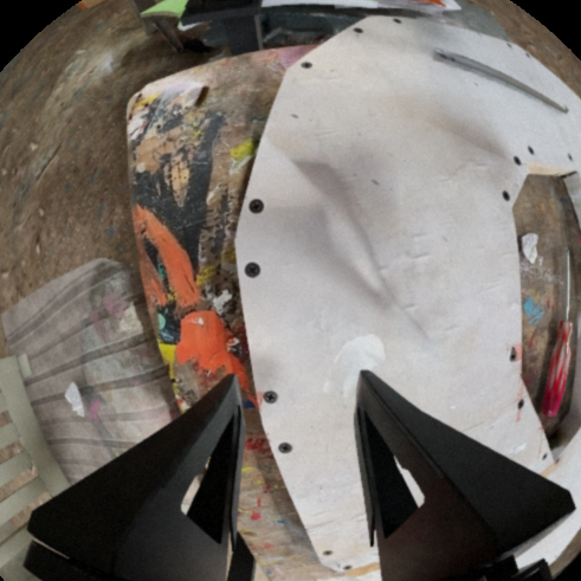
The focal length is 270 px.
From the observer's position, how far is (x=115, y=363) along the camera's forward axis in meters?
0.27

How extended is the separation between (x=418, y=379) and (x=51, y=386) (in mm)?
554

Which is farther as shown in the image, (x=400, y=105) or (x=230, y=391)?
(x=400, y=105)

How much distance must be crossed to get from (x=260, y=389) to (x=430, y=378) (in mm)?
102

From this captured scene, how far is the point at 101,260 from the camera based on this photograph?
0.28 m

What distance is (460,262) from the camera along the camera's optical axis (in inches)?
5.55

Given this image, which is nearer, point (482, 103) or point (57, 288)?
point (482, 103)

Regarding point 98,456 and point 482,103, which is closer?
point 482,103

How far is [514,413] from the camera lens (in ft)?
0.46

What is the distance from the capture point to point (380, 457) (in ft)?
0.24

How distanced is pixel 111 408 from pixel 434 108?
0.47 meters

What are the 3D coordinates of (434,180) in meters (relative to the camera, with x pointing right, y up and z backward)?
(0.088, 0.071, -0.141)

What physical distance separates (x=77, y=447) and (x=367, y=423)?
1.784 ft

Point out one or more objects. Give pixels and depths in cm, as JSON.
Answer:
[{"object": "red handled screwdriver", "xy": [550, 394], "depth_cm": 15.6}]

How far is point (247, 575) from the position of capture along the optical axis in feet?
0.84

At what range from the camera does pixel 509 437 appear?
5.48 inches

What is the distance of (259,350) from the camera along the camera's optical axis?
0.14 m

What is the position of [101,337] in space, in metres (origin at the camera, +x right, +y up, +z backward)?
(-0.236, -0.051, -0.271)
